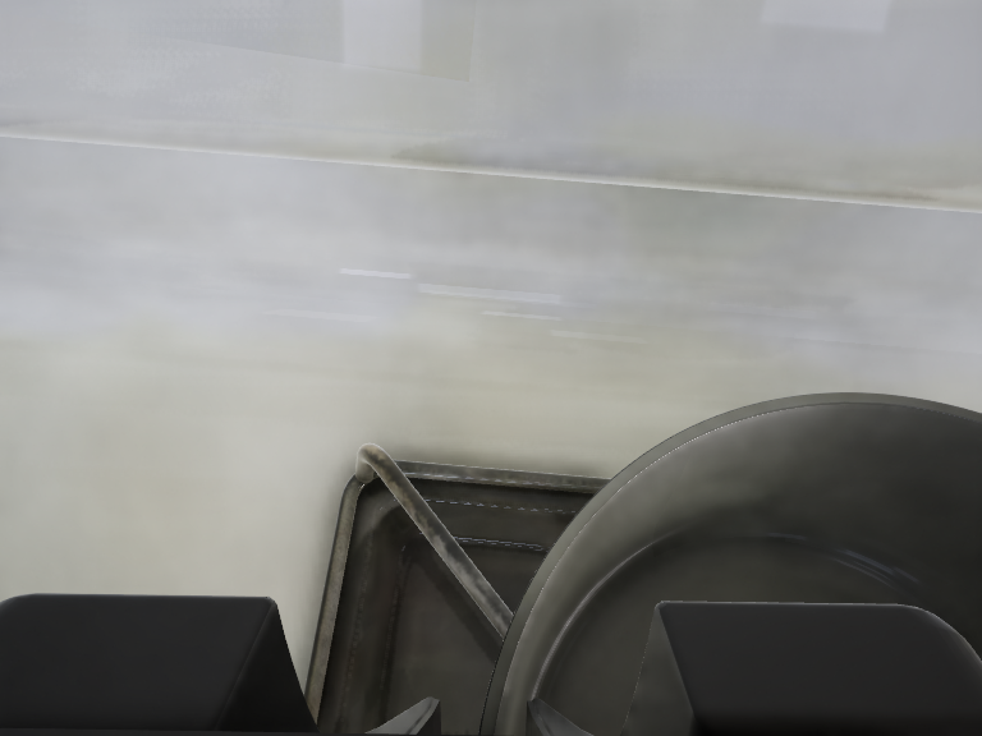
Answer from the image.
sideways + vertical offset from gripper axis to pixel <212, 54>
In cm, please. Use a full sentence.
Lining up the fingers on pixel <212, 54> means moving them 6.0 cm left and 11.8 cm up.
I want to know how far the burner grate is from the camera. In cm, please. Tell me briefly.
The camera depth at the burner grate is 23.8 cm.
How far must you still advance to be level with pixel <303, 336> in cm? Use a full sentence.
Depth-wise, along the approach, pixel <303, 336> lies in front of the fingers by 17.8 cm.
In the approach direction, what's the distance between the fingertips and pixel <212, 54> in cm? Use a full sentence.
Projected onto the approach axis, the distance from the fingertips to pixel <212, 54> comes to 7.1 cm.
Find the depth of pixel <347, 244>. In cm, please. Use a full sentence.
From where the picture was taken, pixel <347, 244> is about 29.4 cm away.
Which direction and how far sideways to align the fingertips with the burner grate in cm? Use a full sentence.
Lining my fingers up with the burner grate takes a sideways move of 1.2 cm left.
Self-check: in my camera frame, up or down to aim at pixel <347, 244>? Use a full sentence.
In the gripper's camera frame, the direction toward pixel <347, 244> is up.
